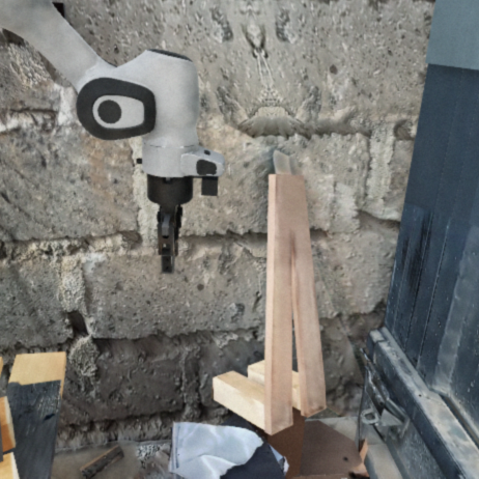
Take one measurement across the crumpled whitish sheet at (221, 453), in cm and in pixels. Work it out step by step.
Real span ≈ 15.5 cm
Opposite edges: (170, 448), (251, 457)
Span in pixels = √((251 − 170)² + (457 − 448)²) = 81 px
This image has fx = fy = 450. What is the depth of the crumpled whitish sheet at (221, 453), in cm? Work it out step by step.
Distance = focal length × real span ÷ span in pixels = 450 × 15.5 ÷ 81 = 86.1 cm
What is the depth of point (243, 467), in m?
0.820
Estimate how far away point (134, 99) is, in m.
0.615
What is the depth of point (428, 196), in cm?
77.9
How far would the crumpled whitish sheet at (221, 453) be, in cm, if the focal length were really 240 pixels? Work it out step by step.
Distance = focal length × real span ÷ span in pixels = 240 × 15.5 ÷ 81 = 45.9 cm
